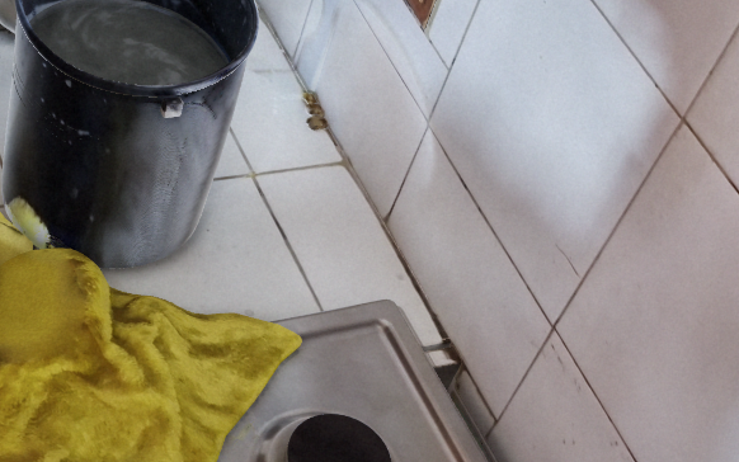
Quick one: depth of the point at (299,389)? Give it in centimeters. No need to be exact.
approximately 100 cm
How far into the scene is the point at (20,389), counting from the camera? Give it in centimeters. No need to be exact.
approximately 92 cm
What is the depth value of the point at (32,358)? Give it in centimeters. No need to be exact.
approximately 93 cm
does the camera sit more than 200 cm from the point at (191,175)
nope
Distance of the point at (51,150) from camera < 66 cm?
nope
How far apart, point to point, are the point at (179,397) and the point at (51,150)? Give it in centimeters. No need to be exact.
approximately 20 cm
